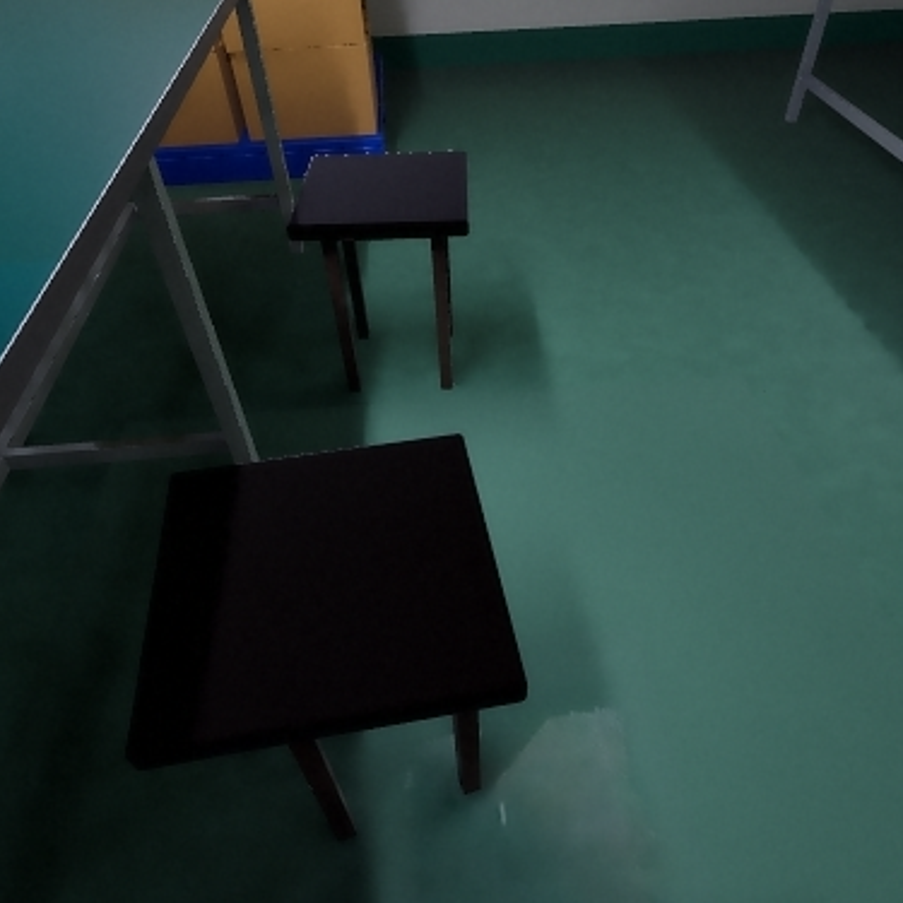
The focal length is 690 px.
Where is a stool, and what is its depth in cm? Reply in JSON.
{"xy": [343, 576], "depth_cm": 75.7}
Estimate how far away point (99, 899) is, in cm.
101.7
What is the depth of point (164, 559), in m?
0.778
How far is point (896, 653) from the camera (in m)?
1.260
